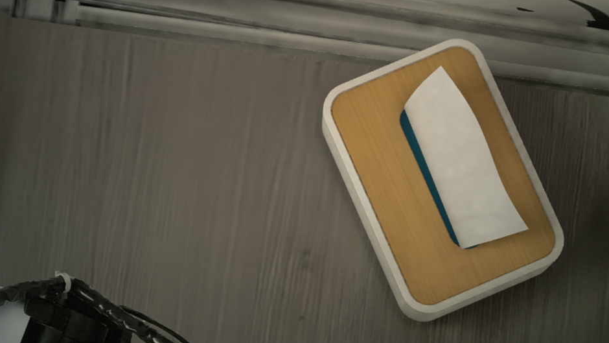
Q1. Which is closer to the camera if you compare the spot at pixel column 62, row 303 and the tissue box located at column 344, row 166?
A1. The spot at pixel column 62, row 303 sits closer.

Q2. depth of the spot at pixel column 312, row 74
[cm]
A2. 190 cm or so.

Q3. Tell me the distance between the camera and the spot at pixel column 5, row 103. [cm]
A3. 189 cm.

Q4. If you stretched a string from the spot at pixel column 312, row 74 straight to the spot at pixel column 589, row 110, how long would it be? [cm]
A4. Best guess: 21 cm.

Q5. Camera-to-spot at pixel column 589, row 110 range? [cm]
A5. The depth is 190 cm.

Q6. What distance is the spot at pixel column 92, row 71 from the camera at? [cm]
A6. Close to 190 cm.

